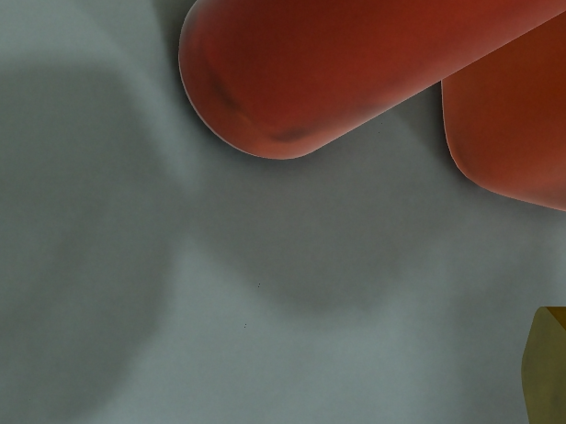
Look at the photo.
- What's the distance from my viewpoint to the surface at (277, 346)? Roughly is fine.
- I'd say 21 centimeters.
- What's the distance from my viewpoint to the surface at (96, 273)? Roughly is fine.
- I'd say 19 centimeters.
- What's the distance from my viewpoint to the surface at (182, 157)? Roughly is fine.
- I'd say 21 centimeters.
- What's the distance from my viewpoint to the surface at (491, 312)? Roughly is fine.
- I'd say 25 centimeters.
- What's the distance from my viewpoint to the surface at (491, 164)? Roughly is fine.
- I'd say 24 centimeters.
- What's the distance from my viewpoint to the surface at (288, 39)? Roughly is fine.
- I'd say 17 centimeters.
